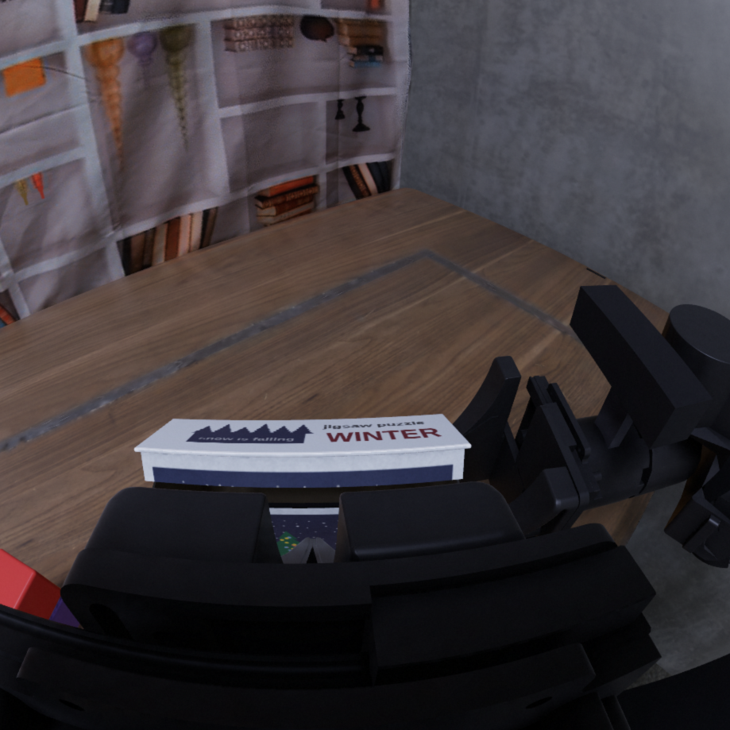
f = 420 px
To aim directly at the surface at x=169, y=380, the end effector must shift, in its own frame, down.
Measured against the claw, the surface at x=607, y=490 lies right.
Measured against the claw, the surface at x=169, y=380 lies left.
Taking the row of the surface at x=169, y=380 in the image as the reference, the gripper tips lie below it.
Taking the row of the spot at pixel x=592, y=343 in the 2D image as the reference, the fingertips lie below it.
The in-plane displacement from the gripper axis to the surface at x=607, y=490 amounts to 16.2 cm to the right and 2.4 cm down.
